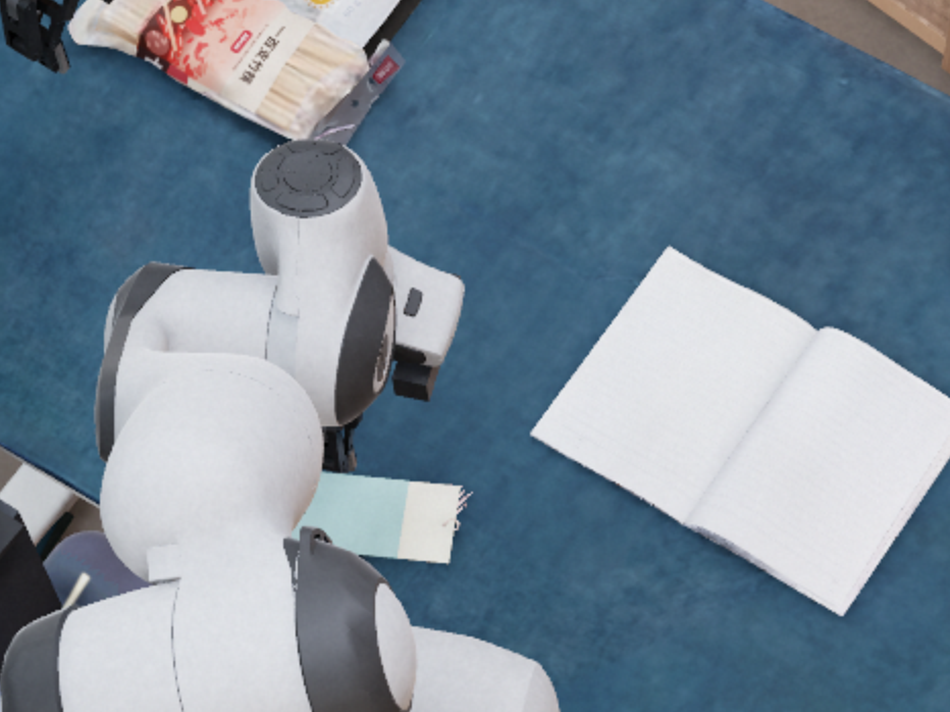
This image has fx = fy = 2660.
Q1. Determine the physical width of the open notebook at (655,411). Use a full sentence.
A1. The real width of the open notebook at (655,411) is about 0.30 m.

Q2. Give the depth of the open notebook at (655,411) relative to the camera. Use a full sentence.
A2. The range from the camera to the open notebook at (655,411) is 2.18 m.

